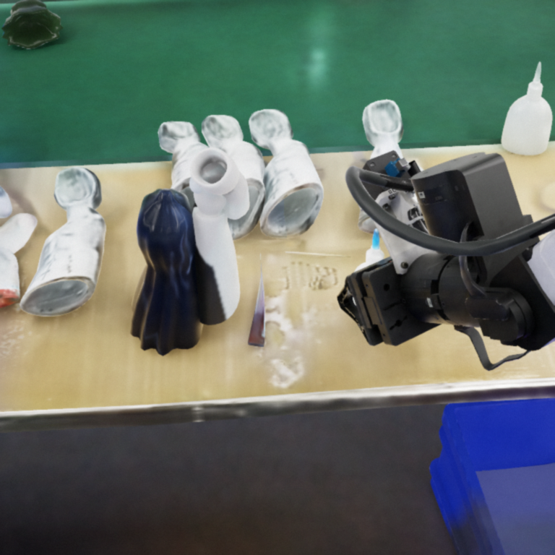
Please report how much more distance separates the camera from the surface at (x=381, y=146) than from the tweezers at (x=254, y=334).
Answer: 150 mm
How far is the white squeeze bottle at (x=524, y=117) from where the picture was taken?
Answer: 1092 mm
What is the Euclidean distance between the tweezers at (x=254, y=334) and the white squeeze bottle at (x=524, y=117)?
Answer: 391 mm
